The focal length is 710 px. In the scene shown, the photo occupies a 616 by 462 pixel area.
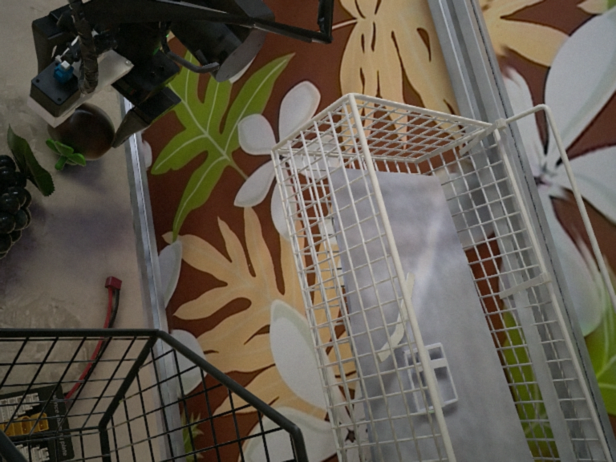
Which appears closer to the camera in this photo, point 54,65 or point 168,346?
point 54,65

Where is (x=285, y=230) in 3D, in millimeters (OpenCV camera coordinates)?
(-21, 0, 691)

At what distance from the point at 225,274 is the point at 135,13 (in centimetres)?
31.8

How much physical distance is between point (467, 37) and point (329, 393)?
0.943 ft

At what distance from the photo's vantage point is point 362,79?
0.643 meters

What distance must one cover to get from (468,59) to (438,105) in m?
0.054

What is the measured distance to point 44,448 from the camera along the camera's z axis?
0.585 metres

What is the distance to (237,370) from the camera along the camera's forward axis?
72.0 cm

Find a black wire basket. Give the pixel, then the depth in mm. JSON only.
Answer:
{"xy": [299, 443], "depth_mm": 265}

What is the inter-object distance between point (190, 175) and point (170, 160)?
0.043 metres

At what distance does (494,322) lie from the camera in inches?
21.33

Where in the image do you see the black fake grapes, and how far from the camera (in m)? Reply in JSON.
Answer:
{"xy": [16, 196], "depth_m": 0.606}

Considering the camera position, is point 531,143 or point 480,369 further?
point 531,143

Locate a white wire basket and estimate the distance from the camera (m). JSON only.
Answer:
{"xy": [367, 156], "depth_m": 0.404}

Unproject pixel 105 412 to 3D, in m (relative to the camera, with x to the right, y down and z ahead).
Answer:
(-0.097, 0.087, 0.340)

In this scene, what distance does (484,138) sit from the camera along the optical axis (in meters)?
0.529

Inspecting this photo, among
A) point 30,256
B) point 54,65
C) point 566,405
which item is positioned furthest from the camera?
point 30,256

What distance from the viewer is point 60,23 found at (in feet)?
2.071

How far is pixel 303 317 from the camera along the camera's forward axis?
2.190ft

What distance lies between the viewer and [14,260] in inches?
25.30
